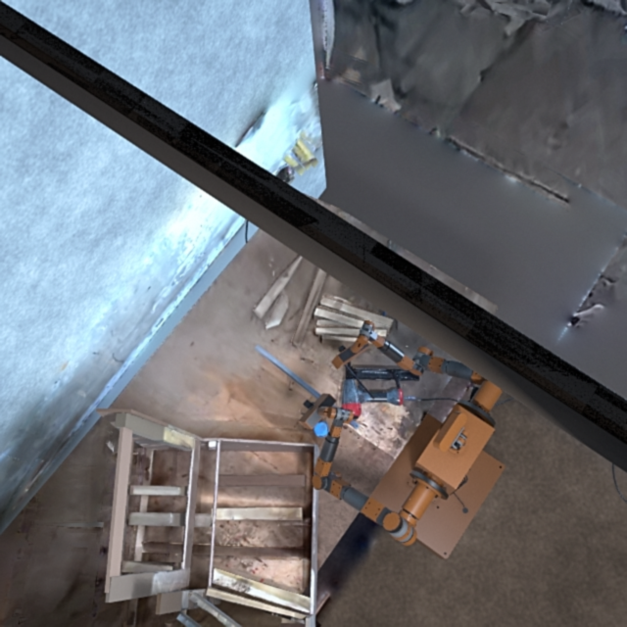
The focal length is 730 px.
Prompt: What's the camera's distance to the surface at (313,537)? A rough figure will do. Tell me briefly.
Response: The distance from the camera to the surface at (313,537) is 3.0 m.

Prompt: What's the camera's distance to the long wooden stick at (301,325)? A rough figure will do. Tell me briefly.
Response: The distance from the camera to the long wooden stick at (301,325) is 3.5 m.

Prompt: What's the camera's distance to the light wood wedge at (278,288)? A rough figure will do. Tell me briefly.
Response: The distance from the camera to the light wood wedge at (278,288) is 3.5 m.

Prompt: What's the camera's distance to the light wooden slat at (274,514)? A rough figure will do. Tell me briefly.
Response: The distance from the camera to the light wooden slat at (274,514) is 3.2 m.

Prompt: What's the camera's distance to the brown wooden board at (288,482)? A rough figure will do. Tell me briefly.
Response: The distance from the camera to the brown wooden board at (288,482) is 3.2 m.

